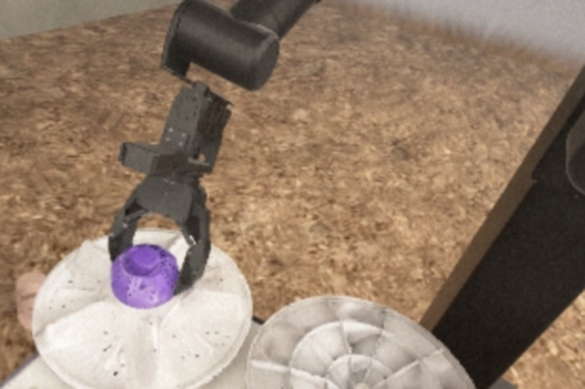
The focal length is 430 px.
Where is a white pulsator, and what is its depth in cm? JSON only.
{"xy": [78, 329], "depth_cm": 57.8}
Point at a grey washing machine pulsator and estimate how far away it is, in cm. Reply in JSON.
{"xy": [377, 388], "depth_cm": 57.1}
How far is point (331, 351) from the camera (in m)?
0.591
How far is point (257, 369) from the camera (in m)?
0.549
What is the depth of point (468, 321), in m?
0.784
